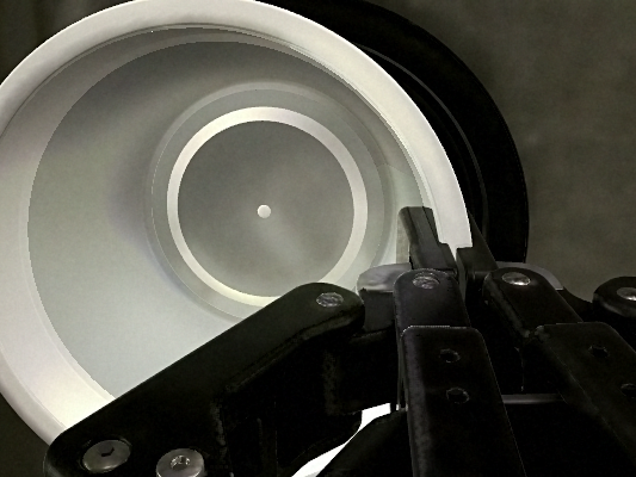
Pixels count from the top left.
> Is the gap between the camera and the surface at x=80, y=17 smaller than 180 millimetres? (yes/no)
No.
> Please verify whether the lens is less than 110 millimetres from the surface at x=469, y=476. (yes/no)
Yes.
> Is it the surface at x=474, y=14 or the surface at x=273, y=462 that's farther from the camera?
The surface at x=474, y=14.
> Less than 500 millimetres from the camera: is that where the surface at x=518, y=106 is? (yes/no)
Yes.
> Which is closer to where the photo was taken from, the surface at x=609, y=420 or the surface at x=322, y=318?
The surface at x=609, y=420.
